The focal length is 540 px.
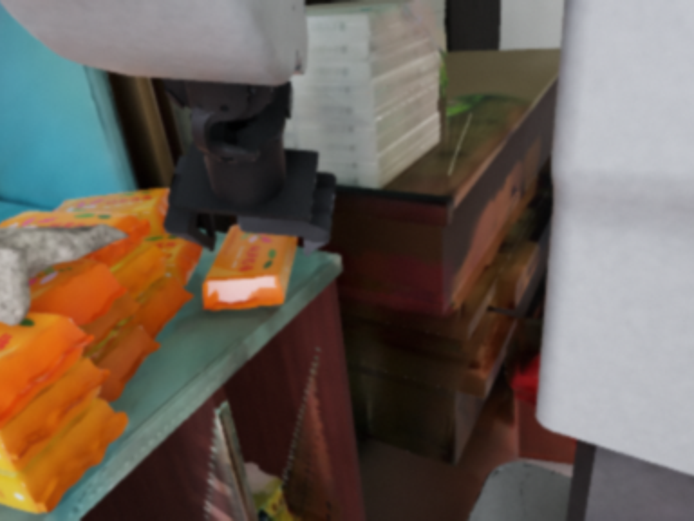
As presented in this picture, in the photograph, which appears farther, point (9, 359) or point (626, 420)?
point (9, 359)

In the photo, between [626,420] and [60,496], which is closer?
[626,420]

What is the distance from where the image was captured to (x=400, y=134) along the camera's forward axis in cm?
66.9

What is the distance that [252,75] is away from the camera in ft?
0.742

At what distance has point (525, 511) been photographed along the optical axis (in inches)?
25.69

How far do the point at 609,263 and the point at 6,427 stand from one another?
0.281m

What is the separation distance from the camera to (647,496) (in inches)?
10.43

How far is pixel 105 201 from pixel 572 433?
0.471 meters

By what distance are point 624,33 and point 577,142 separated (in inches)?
1.34

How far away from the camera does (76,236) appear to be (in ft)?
1.052

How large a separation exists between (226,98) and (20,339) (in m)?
0.165

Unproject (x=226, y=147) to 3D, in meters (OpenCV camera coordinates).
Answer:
(-0.075, -0.070, 0.334)

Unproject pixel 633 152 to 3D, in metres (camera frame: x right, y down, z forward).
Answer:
(0.090, -0.034, 0.171)

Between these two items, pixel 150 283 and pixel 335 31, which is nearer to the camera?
pixel 150 283

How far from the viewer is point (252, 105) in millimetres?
311

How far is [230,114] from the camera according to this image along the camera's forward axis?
308mm

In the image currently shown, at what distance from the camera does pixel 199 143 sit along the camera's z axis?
323mm
